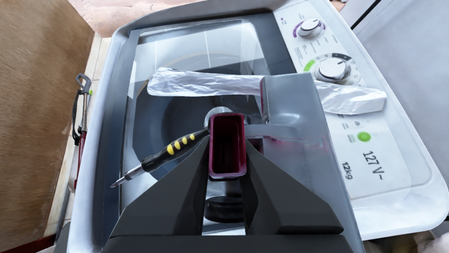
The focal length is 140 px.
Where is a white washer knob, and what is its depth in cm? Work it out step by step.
Position in the image: (335, 70)
Edge pixels: (327, 82), (332, 58)
Size in the image = √((332 − 327)² + (82 − 58)²) = 25 px
Actual size ≈ 5.2 cm
Depth = focal length × actual size / size in the image = 140 × 5.2 / 25 = 29.1 cm
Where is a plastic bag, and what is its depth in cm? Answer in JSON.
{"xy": [212, 86], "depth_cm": 31.3}
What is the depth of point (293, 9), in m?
0.39
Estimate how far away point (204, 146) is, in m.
0.09
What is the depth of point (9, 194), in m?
0.76
